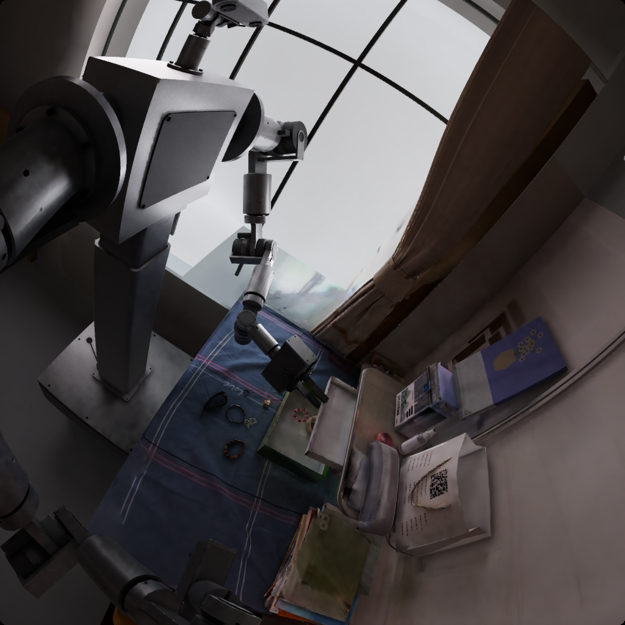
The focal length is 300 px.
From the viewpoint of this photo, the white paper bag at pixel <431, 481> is fifty-six centimetres away.
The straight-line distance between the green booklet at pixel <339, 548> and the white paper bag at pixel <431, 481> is twenty-nine centimetres.
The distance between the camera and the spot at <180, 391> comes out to eighty centimetres.
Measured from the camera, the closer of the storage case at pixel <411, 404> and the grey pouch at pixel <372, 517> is the grey pouch.
